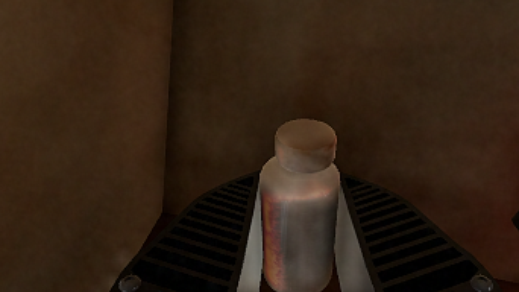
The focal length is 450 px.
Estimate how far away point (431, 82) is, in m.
0.147
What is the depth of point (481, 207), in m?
0.166
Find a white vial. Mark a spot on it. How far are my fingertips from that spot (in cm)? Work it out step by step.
Where the fingertips would meet: at (298, 213), depth ≈ 12.5 cm
White vial: at (299, 231), depth ≈ 11.2 cm
Ahead = object depth - fingertip depth = 11.2 - 12.5 = -1.3 cm
Right of the fingertips ≈ 0.0 cm
Down from the fingertips ≈ 0.3 cm
Total distance = √(ahead² + right² + down²) = √((-1.3)² + 0.0² + 0.3²) = 1.3 cm
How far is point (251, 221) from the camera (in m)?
0.100
